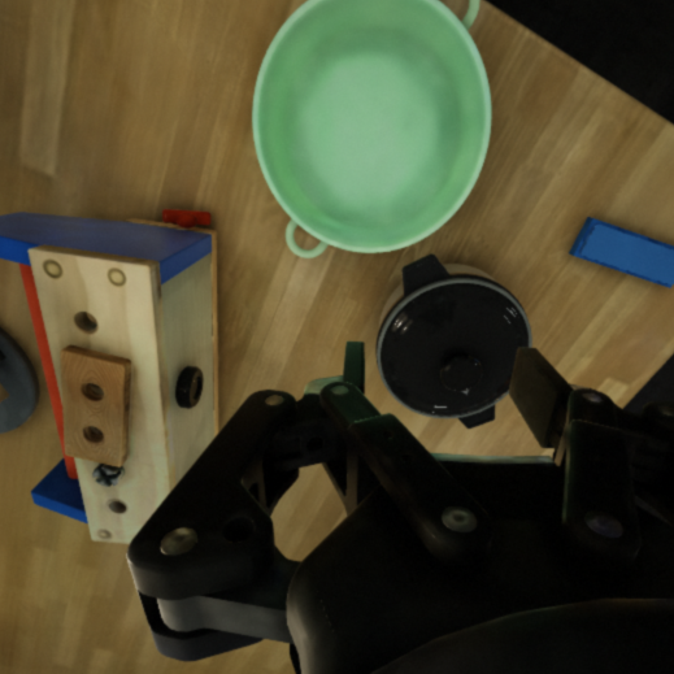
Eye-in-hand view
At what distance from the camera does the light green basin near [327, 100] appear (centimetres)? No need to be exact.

32 cm

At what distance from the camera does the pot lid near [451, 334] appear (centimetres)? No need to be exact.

31 cm

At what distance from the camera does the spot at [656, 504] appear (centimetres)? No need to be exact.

11 cm

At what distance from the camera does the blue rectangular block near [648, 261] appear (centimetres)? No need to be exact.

33 cm

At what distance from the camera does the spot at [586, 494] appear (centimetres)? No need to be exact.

7 cm

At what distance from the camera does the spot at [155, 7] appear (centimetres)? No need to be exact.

31 cm

